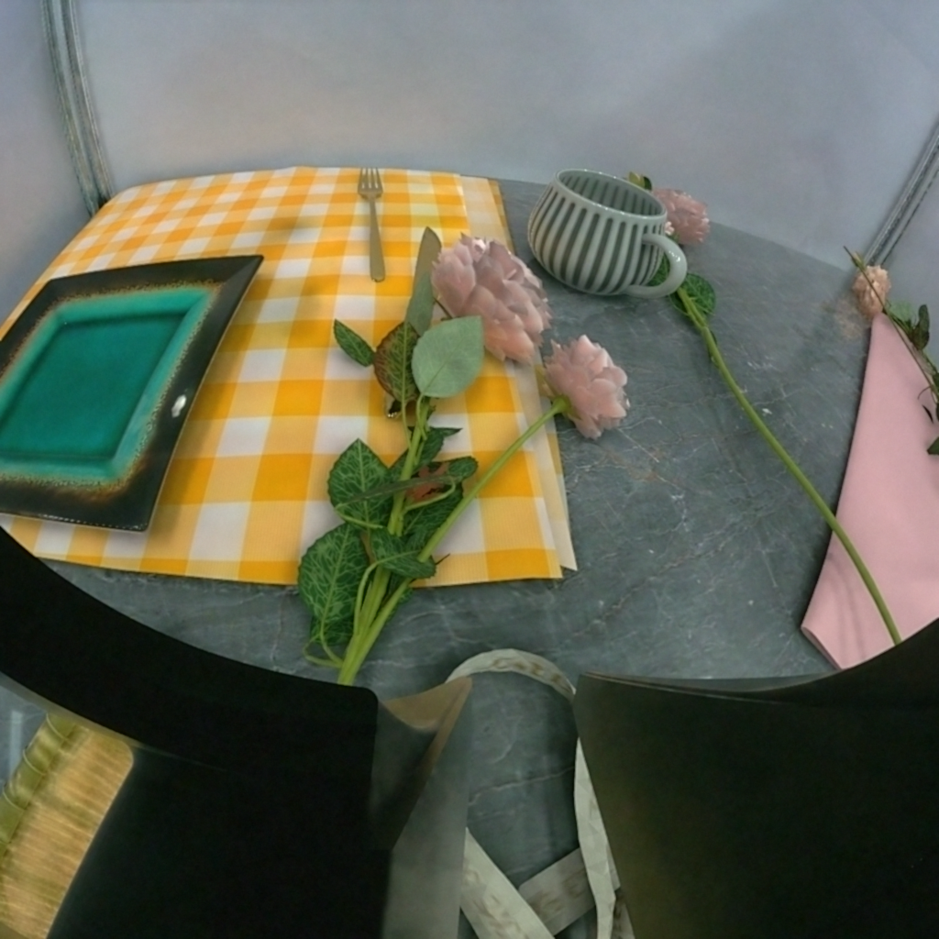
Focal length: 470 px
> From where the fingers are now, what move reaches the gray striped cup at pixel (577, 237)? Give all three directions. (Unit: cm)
right: 6.2; up: 12.6; forward: 25.3
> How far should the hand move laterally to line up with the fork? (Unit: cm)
left: 7.9
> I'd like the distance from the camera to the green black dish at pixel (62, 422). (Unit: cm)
19.7
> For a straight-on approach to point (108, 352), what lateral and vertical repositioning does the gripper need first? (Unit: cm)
left: 24.4; up: 6.8
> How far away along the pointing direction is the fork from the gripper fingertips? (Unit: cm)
26.5
